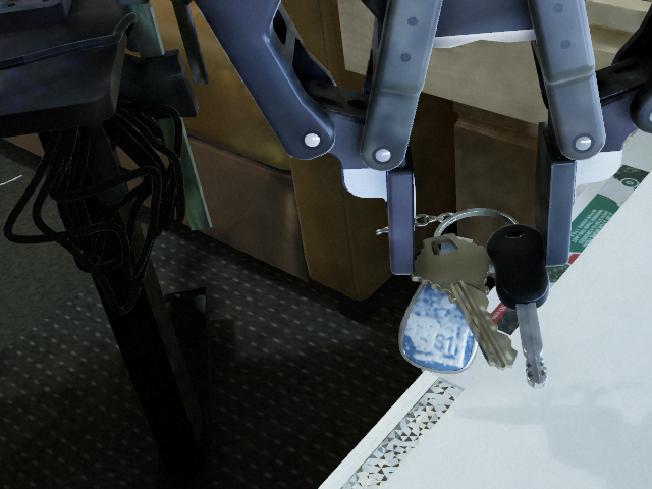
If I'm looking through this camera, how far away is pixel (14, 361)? ~1448 mm
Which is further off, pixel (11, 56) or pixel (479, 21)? pixel (11, 56)
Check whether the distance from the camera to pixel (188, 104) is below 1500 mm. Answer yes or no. yes
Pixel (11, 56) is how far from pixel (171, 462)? ~660 mm
